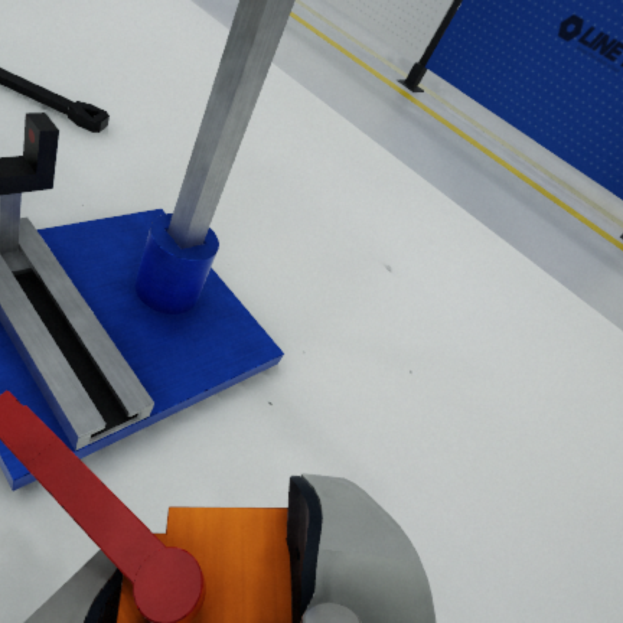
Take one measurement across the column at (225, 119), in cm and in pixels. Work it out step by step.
Real size ≈ 1.8 cm
Edges: (204, 111), (246, 127)
Size in pixels = √((246 − 204)² + (127 − 111)²) = 45 px
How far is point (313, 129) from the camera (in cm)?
54.2
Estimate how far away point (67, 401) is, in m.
0.214
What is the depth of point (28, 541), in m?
0.195
